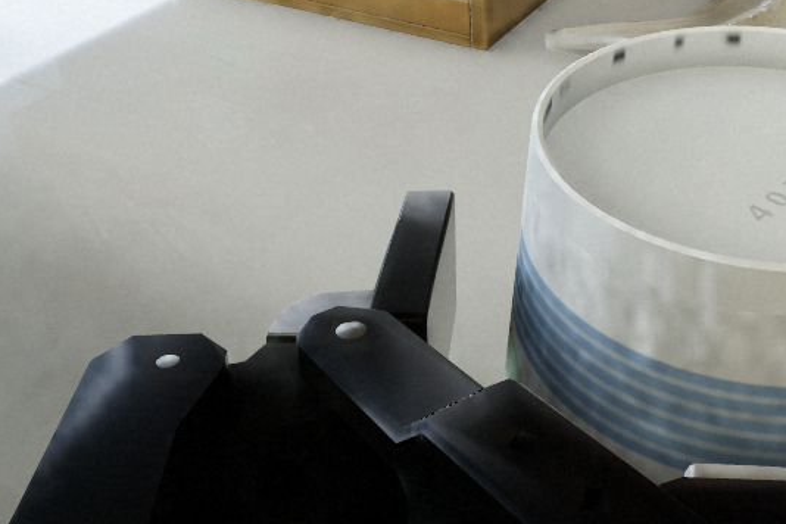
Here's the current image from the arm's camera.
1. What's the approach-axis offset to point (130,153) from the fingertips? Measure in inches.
7.4 in
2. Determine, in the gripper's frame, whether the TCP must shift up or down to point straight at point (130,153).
down
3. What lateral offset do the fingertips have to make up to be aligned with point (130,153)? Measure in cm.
18.0 cm left
